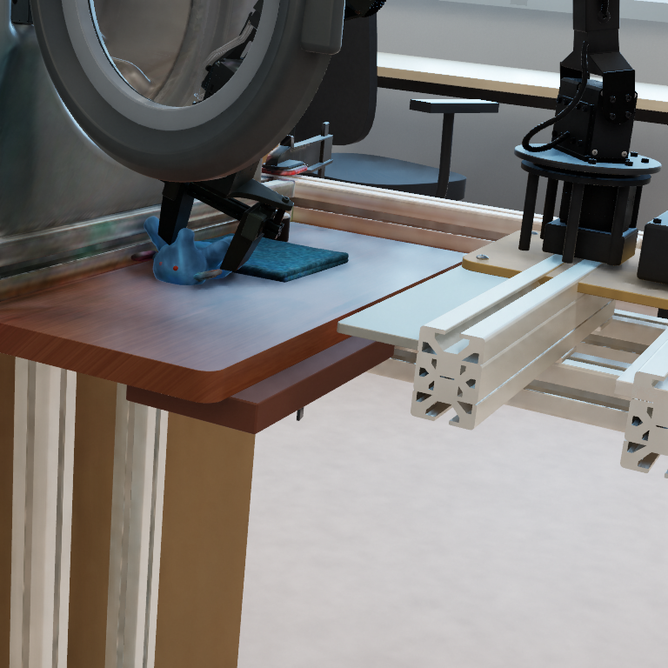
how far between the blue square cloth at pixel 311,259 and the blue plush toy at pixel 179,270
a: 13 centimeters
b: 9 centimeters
a
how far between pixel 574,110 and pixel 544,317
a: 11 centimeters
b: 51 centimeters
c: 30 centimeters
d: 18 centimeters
d
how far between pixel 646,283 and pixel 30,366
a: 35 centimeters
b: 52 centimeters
b
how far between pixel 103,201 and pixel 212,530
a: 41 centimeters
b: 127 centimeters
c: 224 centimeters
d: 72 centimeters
d
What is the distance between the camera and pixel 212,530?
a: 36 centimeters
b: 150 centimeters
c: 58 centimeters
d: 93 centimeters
b
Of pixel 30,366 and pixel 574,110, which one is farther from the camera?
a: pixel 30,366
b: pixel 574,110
a
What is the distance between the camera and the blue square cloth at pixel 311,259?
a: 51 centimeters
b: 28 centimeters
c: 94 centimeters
c
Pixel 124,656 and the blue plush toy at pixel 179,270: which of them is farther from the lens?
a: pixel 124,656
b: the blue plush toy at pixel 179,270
a
